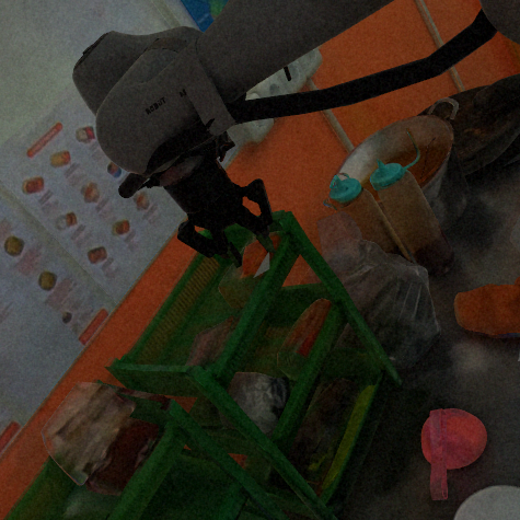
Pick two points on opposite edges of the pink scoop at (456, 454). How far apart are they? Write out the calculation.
Actual size ≈ 7.7 cm
Endpoints: (423, 454), (481, 454)
Size in the image = 481 - 423 = 58 px
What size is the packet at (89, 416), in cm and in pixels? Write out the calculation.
Actual size ≈ 11.6 cm
Endpoints: (58, 463), (110, 386)
Size in the image = sqrt((110 - 58)^2 + (463 - 386)^2) = 93 px
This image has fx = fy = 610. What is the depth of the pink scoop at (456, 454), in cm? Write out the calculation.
Depth = focal length * actual size / size in the image = 610 * 7.7 / 58 = 81.0 cm
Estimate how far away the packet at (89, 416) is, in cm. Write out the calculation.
Depth = focal length * actual size / size in the image = 610 * 11.6 / 93 = 76.1 cm
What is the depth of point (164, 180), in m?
0.75
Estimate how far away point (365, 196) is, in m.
1.12
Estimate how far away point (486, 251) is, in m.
1.13
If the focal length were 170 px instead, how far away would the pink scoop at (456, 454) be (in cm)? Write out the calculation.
Depth = focal length * actual size / size in the image = 170 * 7.7 / 58 = 22.6 cm
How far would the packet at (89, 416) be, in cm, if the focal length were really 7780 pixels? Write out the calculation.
Depth = focal length * actual size / size in the image = 7780 * 11.6 / 93 = 970.4 cm
